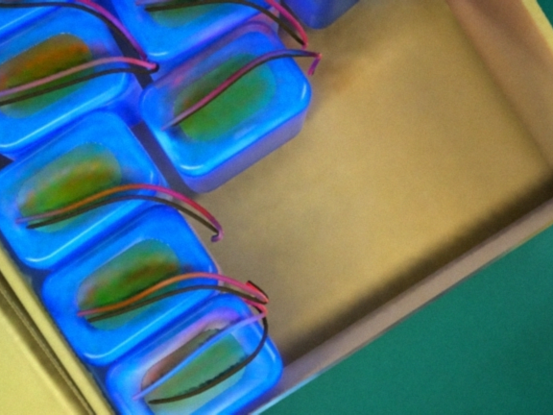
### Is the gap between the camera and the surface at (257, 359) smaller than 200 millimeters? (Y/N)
N

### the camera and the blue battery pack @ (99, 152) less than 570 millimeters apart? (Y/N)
Y

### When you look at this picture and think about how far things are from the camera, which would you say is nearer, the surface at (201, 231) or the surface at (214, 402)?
The surface at (214, 402)

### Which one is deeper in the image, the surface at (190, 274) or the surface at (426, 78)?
The surface at (426, 78)

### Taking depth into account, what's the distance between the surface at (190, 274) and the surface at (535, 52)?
152 millimeters

